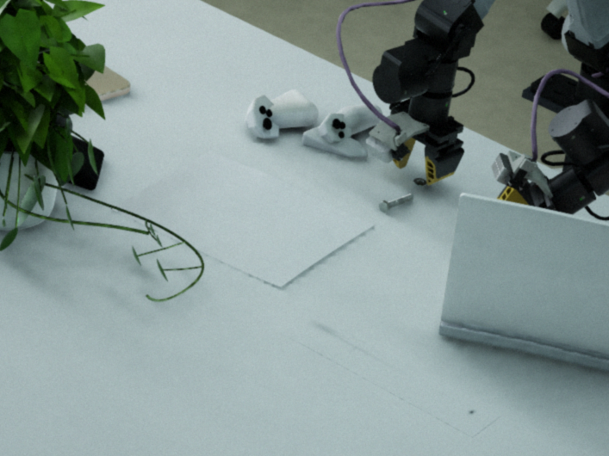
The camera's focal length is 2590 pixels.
Looking at this photo, what's the depth of the green plant at column 15, row 95?
3.41 meters
Check whether the distance from the camera to pixel column 451, row 271 is below 6 meters.
yes
Tell me the distance between the camera and the white flat rectangular sheet at column 239, row 194.
3.68 meters
